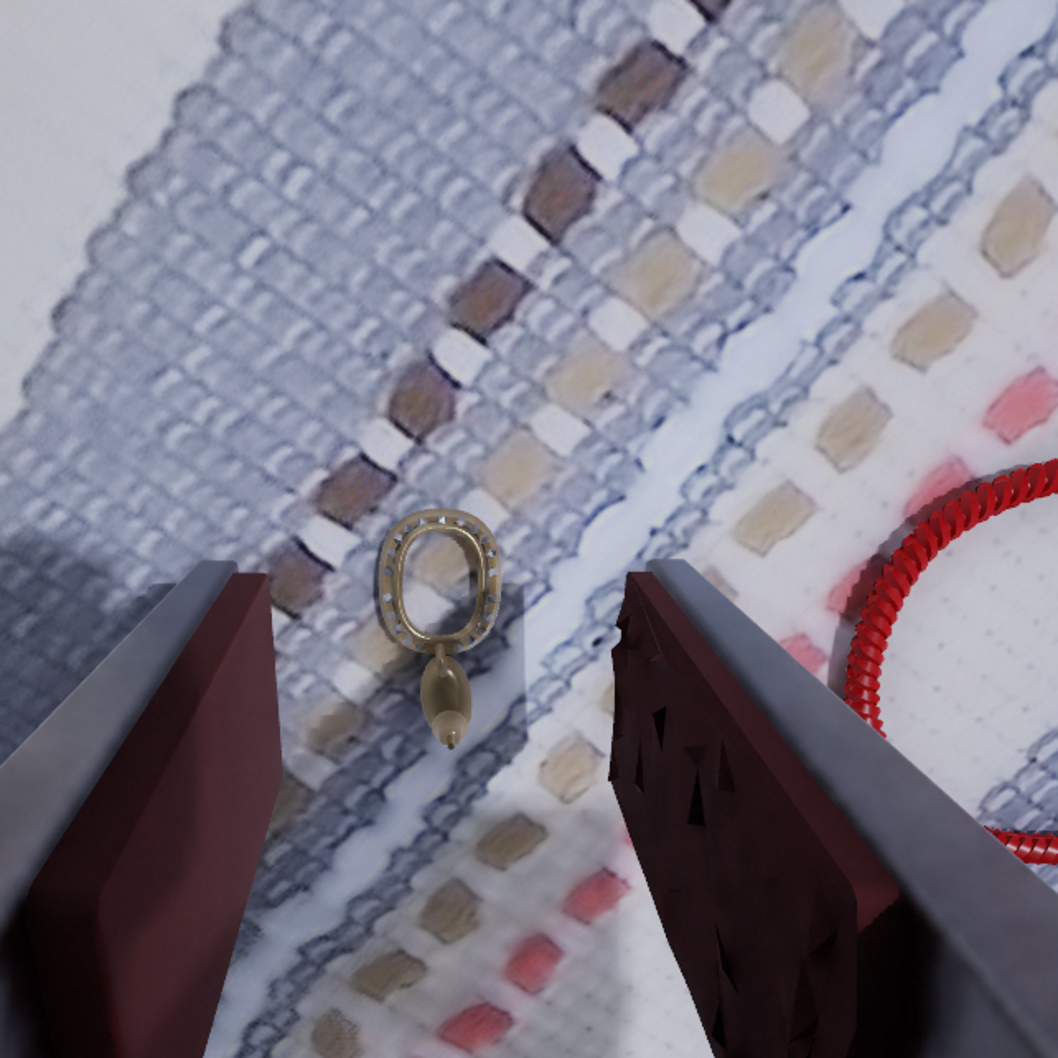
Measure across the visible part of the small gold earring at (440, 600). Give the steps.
True span ≈ 2.7 cm
Edges: (440, 507), (440, 739)
Span in the image = 739 − 507 = 232 px
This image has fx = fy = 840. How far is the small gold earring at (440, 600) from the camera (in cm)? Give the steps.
Distance from the camera = focal length × true span ÷ span in the image = 840 × 2.7 ÷ 232 = 9.8 cm
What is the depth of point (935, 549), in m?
0.096
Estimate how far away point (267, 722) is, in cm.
7.4
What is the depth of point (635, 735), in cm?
6.9
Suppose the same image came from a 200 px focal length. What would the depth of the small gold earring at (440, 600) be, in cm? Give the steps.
Distance from the camera = focal length × true span ÷ span in the image = 200 × 2.7 ÷ 232 = 2.3 cm
